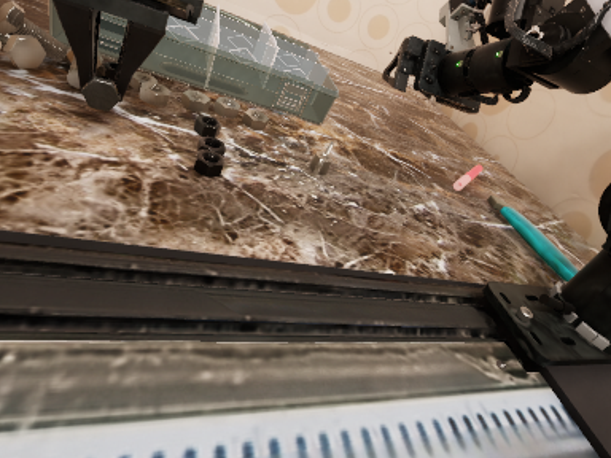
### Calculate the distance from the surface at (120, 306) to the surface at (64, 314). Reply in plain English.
Straight line: 0.022m.

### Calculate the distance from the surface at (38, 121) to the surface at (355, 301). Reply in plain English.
Straight line: 0.251m.

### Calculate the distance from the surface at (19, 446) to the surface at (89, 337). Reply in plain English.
Straight line: 0.045m.

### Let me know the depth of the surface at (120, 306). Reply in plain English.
It's 0.190m away.

